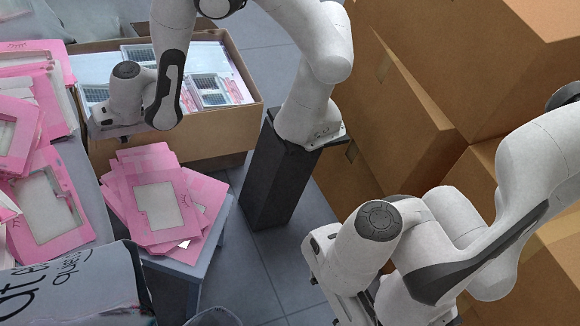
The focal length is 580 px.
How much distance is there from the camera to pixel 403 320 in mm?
1365

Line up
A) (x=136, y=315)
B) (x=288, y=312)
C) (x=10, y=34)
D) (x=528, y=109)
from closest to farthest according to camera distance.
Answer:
(x=136, y=315)
(x=528, y=109)
(x=10, y=34)
(x=288, y=312)

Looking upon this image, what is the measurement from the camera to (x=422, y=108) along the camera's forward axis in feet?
5.209

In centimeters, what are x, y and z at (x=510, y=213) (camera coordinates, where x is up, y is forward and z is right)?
(-7.8, 89.4, 33.8)

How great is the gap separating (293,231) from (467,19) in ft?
3.185

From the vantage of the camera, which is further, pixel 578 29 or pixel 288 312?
pixel 288 312

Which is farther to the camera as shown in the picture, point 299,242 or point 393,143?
point 299,242

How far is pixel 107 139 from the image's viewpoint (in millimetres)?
1732

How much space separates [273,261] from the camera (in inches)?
77.83

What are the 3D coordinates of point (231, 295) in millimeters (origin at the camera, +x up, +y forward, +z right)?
(-423, 1862, -187)

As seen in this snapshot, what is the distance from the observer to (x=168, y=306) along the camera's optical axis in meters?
1.786

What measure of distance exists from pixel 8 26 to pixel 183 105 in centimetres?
55.4

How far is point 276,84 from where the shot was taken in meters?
2.518

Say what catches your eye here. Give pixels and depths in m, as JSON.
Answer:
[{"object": "pink window box", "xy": [173, 216], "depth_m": 1.635}, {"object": "lash tray", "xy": [210, 93], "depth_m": 1.911}, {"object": "low stool", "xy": [163, 261], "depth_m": 1.579}]

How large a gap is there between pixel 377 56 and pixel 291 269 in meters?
0.761

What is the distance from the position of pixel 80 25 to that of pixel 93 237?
138.0 centimetres

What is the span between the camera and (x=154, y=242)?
156.9 centimetres

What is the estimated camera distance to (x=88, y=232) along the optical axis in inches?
53.21
